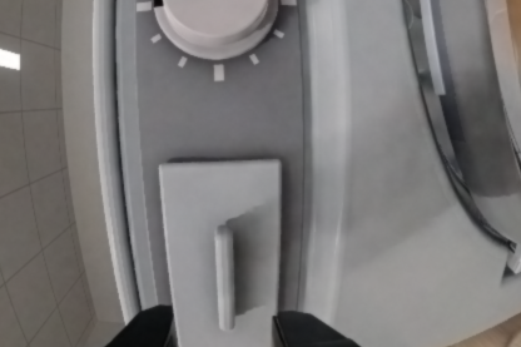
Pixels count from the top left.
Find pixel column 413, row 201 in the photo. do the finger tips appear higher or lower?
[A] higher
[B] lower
B
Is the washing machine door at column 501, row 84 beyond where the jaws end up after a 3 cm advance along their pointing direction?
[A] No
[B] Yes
A
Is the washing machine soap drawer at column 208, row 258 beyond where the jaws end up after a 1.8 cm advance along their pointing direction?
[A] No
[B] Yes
B
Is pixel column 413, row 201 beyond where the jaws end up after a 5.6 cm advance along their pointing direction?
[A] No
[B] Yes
A
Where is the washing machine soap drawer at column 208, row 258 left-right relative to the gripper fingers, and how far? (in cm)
left: 0.5 cm
